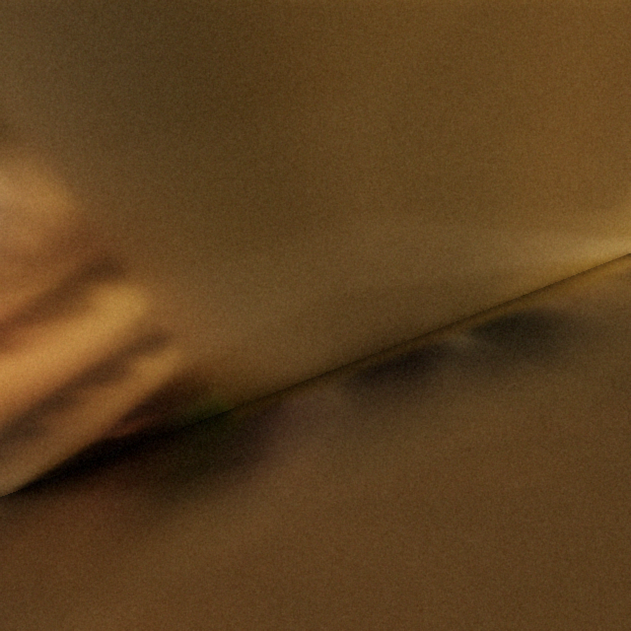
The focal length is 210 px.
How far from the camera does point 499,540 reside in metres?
0.083

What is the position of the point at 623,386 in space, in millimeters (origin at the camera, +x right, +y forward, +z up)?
(172, 116, -40)

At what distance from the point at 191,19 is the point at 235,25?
0.014m

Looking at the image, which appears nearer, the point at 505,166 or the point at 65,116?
the point at 65,116

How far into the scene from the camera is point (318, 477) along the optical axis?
0.114 metres

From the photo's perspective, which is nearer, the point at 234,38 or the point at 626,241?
the point at 234,38

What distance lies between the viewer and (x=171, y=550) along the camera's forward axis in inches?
4.06

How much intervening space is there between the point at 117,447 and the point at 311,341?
161 millimetres

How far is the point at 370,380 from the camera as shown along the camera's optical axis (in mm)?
157

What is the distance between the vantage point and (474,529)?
0.087 meters

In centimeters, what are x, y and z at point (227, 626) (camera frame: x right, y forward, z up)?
(-3.4, 8.1, -12.1)

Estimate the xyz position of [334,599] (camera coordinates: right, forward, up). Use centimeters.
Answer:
(0.7, 8.1, -11.0)

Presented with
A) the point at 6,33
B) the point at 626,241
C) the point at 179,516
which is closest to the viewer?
the point at 6,33

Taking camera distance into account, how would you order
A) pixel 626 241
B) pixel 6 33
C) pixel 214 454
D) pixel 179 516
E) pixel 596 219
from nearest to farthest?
pixel 6 33 < pixel 179 516 < pixel 214 454 < pixel 596 219 < pixel 626 241

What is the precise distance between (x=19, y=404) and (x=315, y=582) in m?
0.182

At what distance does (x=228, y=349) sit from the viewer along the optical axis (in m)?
0.138

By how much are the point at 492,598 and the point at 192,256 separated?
183 millimetres

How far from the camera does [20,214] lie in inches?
3.28

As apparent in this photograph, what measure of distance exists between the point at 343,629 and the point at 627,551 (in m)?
0.106

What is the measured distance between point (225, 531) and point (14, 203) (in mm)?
170

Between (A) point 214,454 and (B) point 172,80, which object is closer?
(B) point 172,80

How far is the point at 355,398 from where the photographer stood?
147 mm

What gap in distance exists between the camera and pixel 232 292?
0.120m
